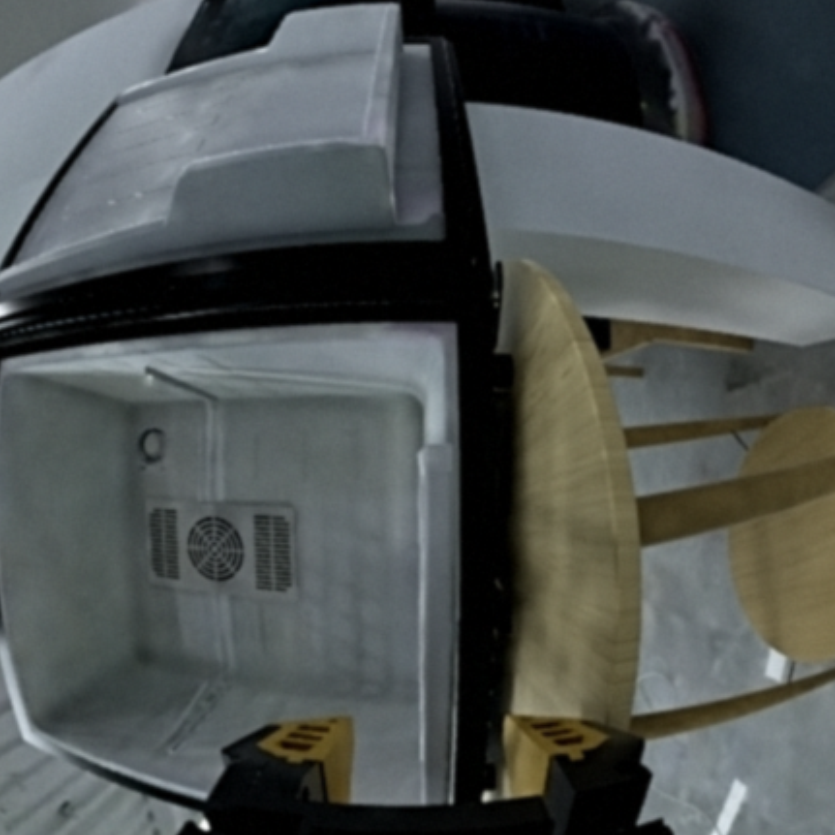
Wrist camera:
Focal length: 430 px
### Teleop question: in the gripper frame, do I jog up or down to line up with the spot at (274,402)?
Shift up.

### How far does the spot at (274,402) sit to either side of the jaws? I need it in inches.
Best guess: 6.5 inches to the left.

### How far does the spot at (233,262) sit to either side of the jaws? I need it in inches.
Best guess: 4.6 inches to the left.

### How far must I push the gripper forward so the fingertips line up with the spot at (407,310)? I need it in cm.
11.4 centimeters.

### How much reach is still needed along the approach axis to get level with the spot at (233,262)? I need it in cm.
7.7 centimeters along the approach axis.

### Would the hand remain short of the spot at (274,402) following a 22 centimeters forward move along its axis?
Yes

